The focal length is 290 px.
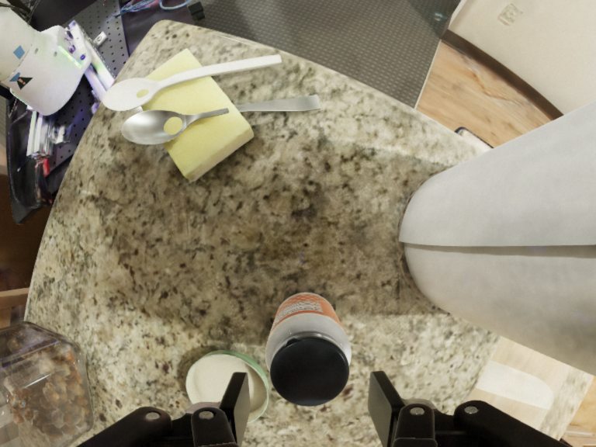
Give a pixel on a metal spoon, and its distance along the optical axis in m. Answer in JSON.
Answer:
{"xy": [150, 127], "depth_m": 0.222}

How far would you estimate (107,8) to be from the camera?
498mm

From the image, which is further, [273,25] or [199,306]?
[273,25]

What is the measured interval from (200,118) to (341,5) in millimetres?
1563

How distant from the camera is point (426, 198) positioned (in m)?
0.21

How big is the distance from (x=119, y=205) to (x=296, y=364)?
0.22 meters

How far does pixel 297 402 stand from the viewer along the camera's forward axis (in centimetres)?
13.1

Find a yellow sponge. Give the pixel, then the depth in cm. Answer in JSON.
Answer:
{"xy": [236, 132], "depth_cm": 22.7}

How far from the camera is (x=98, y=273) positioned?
242mm

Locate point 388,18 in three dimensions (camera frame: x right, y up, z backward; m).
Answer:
(0.493, 1.119, -1.282)

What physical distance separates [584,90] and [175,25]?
1816 millimetres

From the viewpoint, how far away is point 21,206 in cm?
47.8

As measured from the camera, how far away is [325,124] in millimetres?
249

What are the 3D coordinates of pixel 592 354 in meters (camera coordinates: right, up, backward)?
(0.108, -0.048, -0.061)

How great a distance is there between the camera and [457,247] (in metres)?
0.15

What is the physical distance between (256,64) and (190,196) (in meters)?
0.13

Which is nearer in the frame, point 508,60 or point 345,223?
point 345,223

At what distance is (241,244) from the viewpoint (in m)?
0.24
